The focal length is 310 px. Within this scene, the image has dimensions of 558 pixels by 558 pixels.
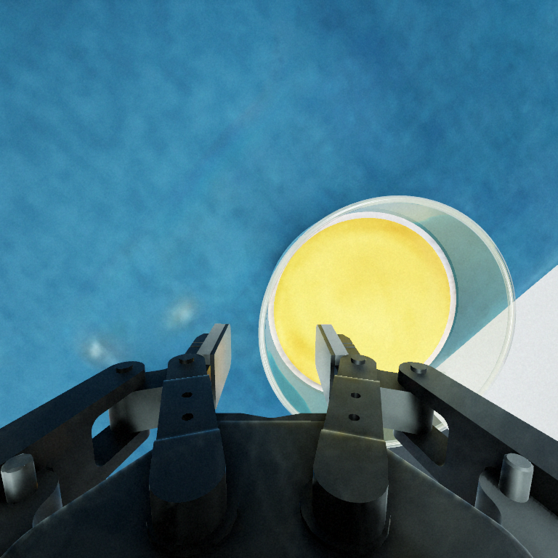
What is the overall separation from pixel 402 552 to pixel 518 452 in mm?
37

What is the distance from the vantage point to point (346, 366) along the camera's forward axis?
0.339ft

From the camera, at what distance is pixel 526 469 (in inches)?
2.43

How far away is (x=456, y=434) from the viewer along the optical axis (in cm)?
8.1

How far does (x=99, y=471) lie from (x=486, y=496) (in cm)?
9.4

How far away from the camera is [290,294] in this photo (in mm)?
190

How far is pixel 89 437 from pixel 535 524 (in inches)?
3.92

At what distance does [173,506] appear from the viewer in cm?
4.6

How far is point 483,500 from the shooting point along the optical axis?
0.065 meters

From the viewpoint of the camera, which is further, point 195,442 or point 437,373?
point 437,373

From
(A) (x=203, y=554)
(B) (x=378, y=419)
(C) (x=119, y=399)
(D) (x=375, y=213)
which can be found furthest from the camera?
(D) (x=375, y=213)

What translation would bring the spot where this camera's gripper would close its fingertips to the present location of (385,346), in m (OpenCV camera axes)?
(0.071, 0.011, 0.053)

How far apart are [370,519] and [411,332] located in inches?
6.67

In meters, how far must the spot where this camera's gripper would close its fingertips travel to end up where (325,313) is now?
0.057

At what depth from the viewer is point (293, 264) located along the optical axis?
187 mm

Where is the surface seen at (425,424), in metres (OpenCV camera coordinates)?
(0.046, 0.046, 0.099)

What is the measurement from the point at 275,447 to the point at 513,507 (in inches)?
1.88

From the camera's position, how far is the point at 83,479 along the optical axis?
0.080 m

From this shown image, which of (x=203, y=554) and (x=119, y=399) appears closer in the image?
(x=203, y=554)

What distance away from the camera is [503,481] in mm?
64

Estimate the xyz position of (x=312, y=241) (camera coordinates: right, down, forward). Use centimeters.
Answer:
(1.9, -2.2, 18.5)

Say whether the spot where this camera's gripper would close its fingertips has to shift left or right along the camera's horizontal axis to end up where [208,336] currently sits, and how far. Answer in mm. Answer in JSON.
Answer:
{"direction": "left", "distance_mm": 27}

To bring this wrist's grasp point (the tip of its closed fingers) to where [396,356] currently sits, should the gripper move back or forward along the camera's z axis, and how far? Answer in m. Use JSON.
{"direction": "forward", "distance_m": 0.055}

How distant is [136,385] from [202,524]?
6.0 cm

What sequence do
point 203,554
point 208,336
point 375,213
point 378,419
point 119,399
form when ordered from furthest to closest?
point 375,213
point 208,336
point 119,399
point 378,419
point 203,554

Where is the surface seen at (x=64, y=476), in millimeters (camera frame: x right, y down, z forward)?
(-51, 47, 75)

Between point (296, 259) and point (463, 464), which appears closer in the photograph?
point (463, 464)
